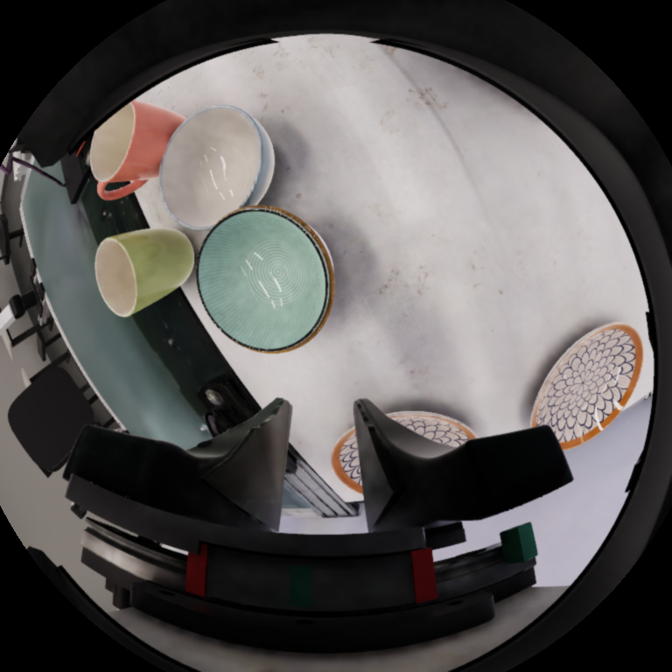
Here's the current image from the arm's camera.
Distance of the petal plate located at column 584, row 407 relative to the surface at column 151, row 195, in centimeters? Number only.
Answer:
66.9
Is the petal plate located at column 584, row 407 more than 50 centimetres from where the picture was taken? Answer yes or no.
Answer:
no
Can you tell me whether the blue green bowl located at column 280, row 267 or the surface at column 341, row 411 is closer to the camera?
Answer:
blue green bowl located at column 280, row 267
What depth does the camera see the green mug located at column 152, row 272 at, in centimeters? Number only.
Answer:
19.4
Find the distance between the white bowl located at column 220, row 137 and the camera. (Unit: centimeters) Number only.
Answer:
18.5
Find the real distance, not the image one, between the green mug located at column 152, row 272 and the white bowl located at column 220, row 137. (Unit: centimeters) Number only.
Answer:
14.8
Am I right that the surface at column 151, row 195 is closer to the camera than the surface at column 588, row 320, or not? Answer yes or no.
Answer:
no
